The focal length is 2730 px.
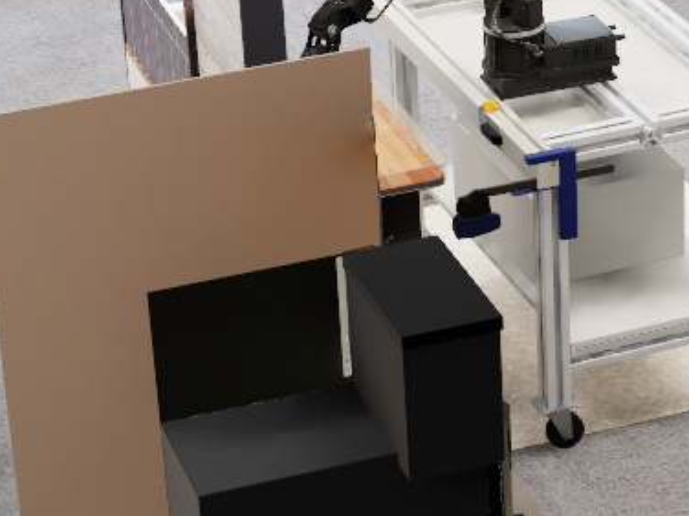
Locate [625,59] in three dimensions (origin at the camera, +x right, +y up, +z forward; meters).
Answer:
(0.445, 0.315, 4.317)

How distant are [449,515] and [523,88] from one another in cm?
76.2

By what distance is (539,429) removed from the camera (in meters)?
4.280

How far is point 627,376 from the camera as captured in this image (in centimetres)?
441.0

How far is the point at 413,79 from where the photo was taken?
456.1cm

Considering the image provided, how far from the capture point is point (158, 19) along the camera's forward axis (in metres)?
4.299

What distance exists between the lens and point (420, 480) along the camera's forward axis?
3.620 meters

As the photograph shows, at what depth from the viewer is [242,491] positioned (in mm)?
3541

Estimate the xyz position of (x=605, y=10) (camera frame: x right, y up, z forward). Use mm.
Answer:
(431, 410, 4499)

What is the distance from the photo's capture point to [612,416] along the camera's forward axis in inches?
169.36

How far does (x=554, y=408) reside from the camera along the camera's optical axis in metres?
4.170

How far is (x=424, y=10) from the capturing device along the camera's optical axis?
4512 mm

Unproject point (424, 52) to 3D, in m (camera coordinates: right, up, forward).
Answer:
(0.125, 0.324, 4.287)
